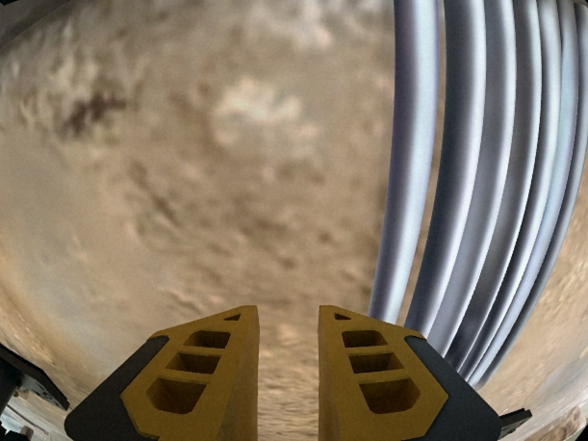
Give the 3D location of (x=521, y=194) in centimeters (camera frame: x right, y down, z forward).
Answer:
(7.1, -0.8, 6.6)

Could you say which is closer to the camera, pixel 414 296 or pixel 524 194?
pixel 524 194

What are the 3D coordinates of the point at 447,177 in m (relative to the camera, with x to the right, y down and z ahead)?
(0.042, -0.012, 0.068)

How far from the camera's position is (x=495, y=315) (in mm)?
91

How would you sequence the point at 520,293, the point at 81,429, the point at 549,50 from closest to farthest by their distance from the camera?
1. the point at 81,429
2. the point at 549,50
3. the point at 520,293

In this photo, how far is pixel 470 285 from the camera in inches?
3.23

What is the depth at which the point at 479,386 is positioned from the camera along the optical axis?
12.3cm

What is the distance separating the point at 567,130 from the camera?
0.182 feet

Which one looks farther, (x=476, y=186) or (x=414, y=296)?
(x=414, y=296)

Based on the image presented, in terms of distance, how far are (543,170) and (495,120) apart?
0.091 feet

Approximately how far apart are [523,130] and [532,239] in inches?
1.58

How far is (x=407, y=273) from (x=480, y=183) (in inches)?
1.41

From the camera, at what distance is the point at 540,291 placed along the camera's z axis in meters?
0.09

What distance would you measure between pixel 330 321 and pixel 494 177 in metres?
0.06

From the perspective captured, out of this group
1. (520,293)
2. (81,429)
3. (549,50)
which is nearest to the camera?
(81,429)

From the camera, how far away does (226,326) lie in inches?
2.77

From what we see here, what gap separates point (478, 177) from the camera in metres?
0.07

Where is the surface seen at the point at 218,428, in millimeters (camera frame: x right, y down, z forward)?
(-11, 32, 33)

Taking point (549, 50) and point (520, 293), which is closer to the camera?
point (549, 50)

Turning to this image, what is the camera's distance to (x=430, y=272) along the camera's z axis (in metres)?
0.08

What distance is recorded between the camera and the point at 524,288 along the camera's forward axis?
84mm

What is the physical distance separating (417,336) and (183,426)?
0.185 feet

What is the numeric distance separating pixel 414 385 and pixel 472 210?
0.06m
